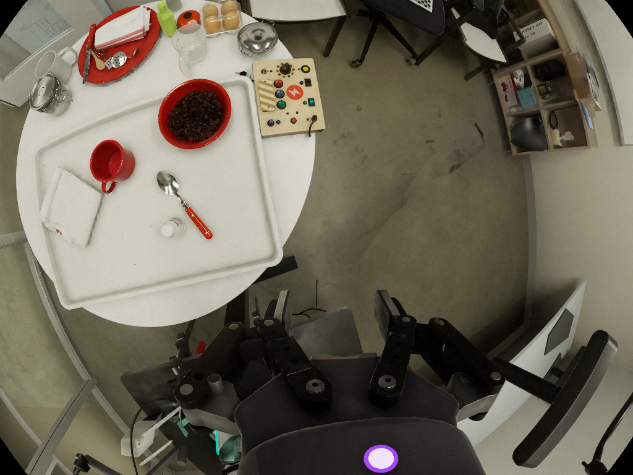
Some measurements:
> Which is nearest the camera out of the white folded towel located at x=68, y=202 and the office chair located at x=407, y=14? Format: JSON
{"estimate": "white folded towel"}
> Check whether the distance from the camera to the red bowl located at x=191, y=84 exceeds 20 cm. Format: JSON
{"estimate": true}
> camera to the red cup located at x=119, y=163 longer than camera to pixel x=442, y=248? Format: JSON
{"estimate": false}
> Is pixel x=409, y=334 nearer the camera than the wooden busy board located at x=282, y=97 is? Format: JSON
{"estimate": true}
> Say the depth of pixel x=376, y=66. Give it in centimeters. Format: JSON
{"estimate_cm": 133.7}
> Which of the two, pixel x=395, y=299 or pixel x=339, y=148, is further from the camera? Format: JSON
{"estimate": "pixel x=339, y=148"}
